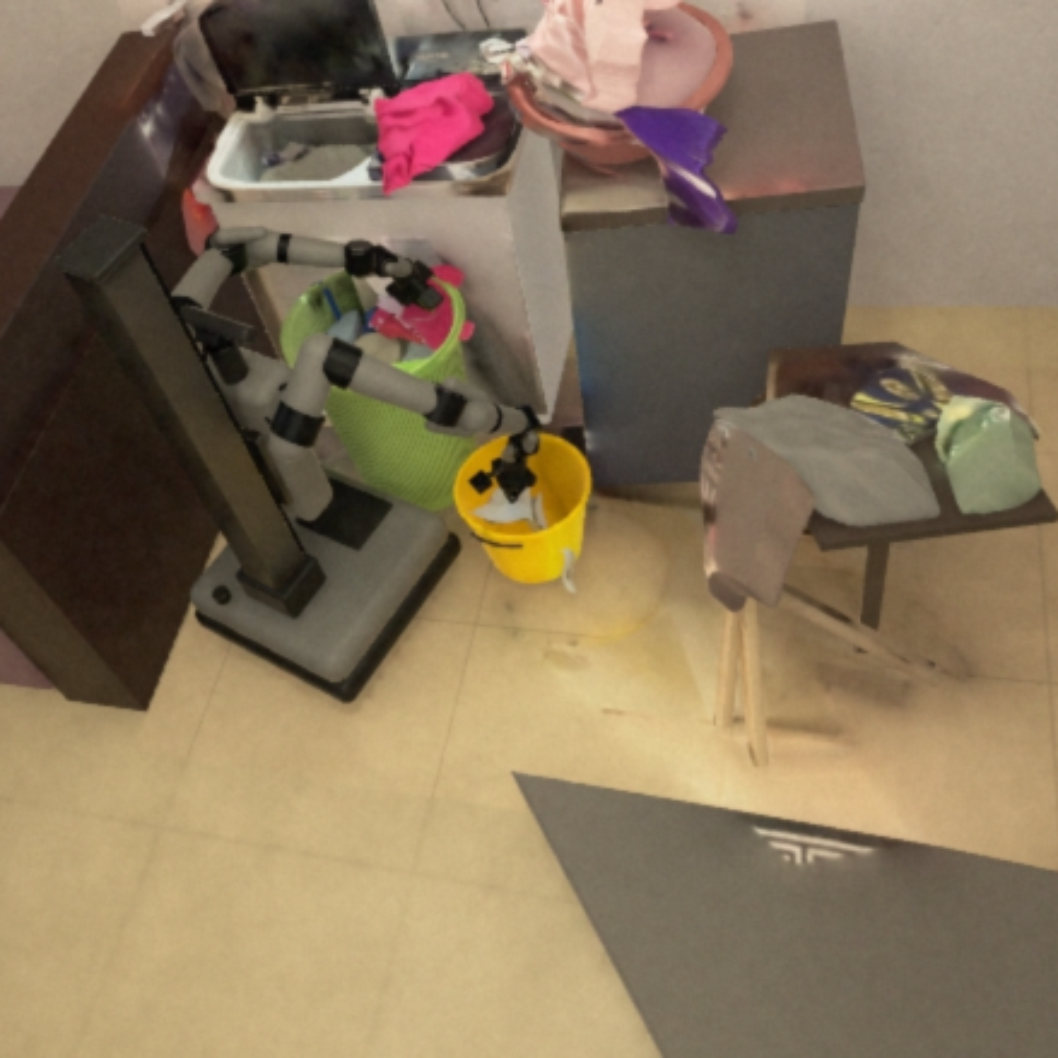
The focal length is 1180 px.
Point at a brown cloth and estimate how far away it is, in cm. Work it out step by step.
Position in the image: (741, 502)
Endpoints: (759, 441), (759, 602)
Size in the image = 602 − 441 = 161 px
True size ≈ 28.9 cm
Distance = focal length × true size ÷ size in the image = 1180 × 28.9 ÷ 161 = 211.8 cm
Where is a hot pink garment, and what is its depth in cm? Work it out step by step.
Position in the image: (432, 121)
Endpoints: (378, 147), (486, 111)
Size in the image = √((486 − 378)² + (147 − 111)²) = 114 px
True size ≈ 25.1 cm
Distance = focal length × true size ÷ size in the image = 1180 × 25.1 ÷ 114 = 259.8 cm
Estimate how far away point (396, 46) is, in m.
2.764
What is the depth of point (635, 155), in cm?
228.9
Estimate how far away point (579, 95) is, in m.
2.200
